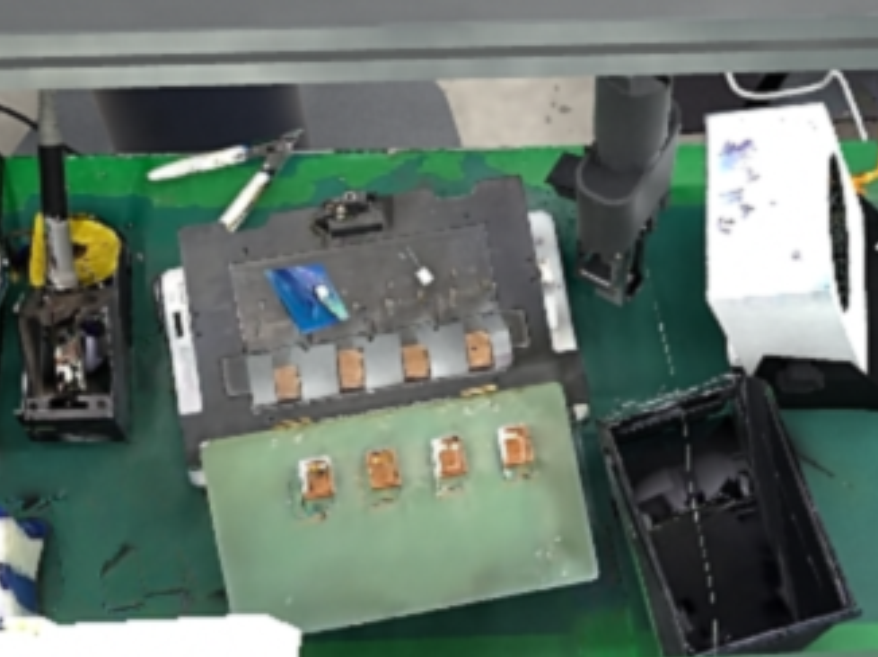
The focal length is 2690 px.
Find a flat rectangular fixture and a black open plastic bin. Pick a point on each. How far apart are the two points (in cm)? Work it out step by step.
Flat rectangular fixture: pixel (346, 477), depth ≈ 183.4 cm
Black open plastic bin: pixel (752, 574), depth ≈ 196.7 cm
Offset across the image ≈ 28.6 cm
Depth offset = 196.7 - 183.4 = 13.3 cm
Distance = √(offset across the image² + depth offset²) = √(28.6² + 13.3²) = 31.5 cm
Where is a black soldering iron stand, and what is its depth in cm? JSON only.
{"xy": [79, 394], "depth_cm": 197.1}
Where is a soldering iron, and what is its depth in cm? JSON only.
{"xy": [47, 130], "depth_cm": 186.6}
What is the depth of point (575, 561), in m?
1.828
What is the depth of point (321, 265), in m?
1.905
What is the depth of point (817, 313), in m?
1.832
